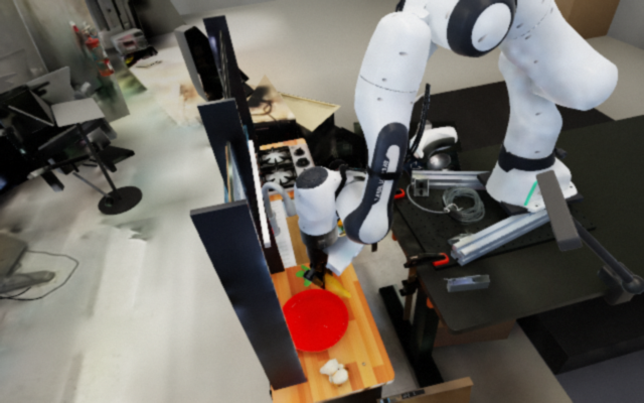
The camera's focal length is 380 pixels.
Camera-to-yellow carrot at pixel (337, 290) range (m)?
0.96 metres
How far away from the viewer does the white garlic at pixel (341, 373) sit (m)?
0.85 metres
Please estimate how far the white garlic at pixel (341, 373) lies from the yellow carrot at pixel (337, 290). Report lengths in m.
0.20 metres
